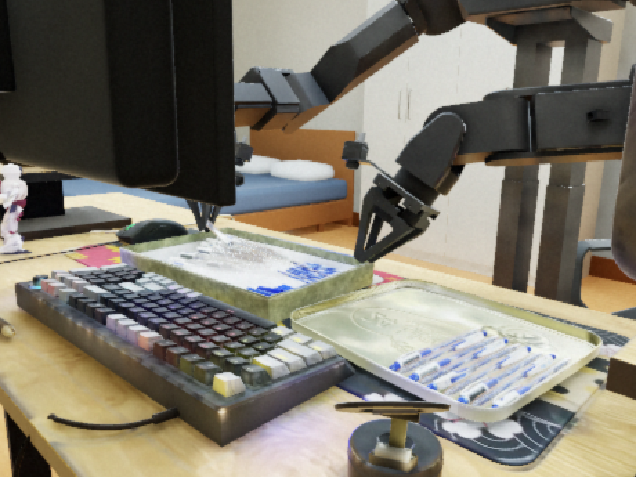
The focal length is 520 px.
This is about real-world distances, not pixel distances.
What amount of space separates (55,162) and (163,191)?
0.097 m

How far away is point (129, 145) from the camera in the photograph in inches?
13.29

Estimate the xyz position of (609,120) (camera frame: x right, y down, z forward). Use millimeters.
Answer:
(301, -121, 533)

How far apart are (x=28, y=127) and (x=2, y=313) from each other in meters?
0.260

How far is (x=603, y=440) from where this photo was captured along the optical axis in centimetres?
37.6

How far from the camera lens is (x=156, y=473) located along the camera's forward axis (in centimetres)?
33.7

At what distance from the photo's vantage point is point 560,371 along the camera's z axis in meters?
0.441

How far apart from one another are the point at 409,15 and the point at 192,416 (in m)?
0.885

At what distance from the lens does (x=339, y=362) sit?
17.54 inches

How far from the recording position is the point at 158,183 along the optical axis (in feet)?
1.176

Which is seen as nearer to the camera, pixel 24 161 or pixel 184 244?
pixel 24 161

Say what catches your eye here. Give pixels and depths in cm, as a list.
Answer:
- black phone holder (396, 465): 30.2 cm
- pen (416, 354): 47.5 cm

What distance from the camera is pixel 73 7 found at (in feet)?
1.150

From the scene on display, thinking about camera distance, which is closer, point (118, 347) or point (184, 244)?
point (118, 347)

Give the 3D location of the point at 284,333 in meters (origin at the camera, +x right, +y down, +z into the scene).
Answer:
(-0.031, 0.087, 0.478)

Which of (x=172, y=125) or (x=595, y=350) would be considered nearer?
(x=172, y=125)

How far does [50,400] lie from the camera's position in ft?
1.382

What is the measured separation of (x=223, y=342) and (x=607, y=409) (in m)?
0.320
